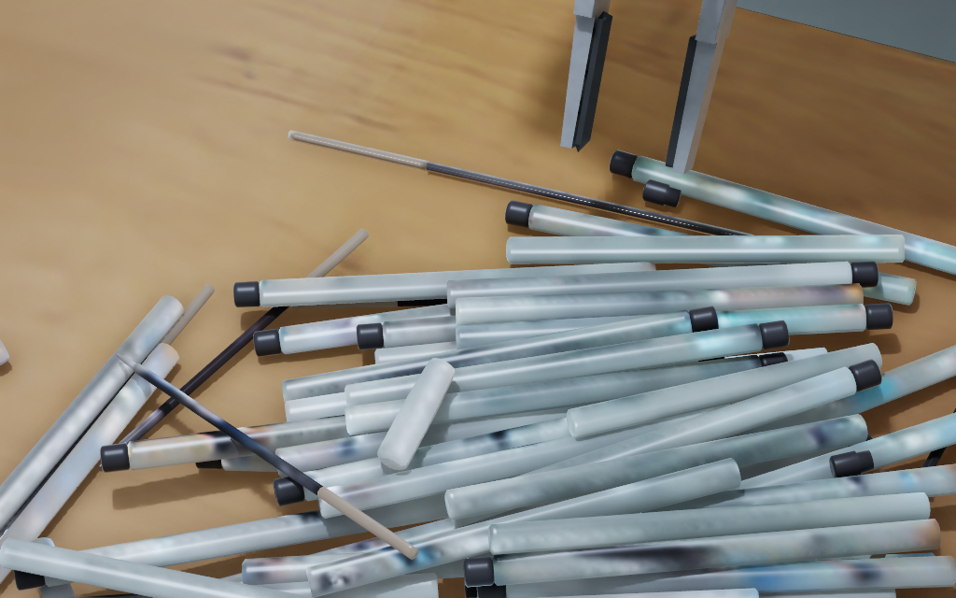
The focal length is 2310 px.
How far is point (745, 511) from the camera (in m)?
0.707
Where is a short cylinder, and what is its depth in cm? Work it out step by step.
Location: (417, 400)
Endpoints: (388, 467), (445, 361)
Span in pixels = sqrt((445 - 388)^2 + (467 - 361)^2) = 120 px
Real span ≈ 3.9 cm
Depth = focal length * real span / span in pixels = 2310 * 3.9 / 120 = 75.1 cm
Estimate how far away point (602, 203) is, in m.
0.826
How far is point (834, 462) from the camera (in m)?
0.723
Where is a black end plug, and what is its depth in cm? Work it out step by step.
Location: (659, 189)
Endpoints: (643, 188), (680, 199)
Span in pixels = sqrt((680 - 643)^2 + (199 - 188)^2) = 39 px
Real span ≈ 1.4 cm
Depth = focal length * real span / span in pixels = 2310 * 1.4 / 39 = 82.9 cm
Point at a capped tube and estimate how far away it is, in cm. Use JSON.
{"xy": [156, 453], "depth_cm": 74.4}
